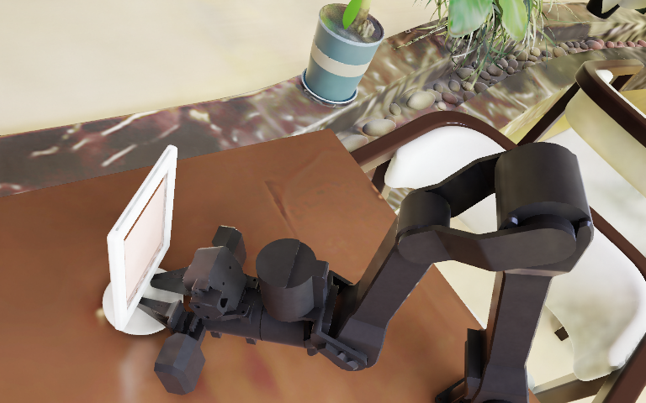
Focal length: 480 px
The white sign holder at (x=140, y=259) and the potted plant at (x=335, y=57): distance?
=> 1304 mm.
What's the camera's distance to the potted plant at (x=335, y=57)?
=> 1639 mm.
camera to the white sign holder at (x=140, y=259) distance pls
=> 478 mm.
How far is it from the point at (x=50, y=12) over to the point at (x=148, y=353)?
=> 1966 mm.
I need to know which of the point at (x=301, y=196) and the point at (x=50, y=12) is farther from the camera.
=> The point at (x=50, y=12).
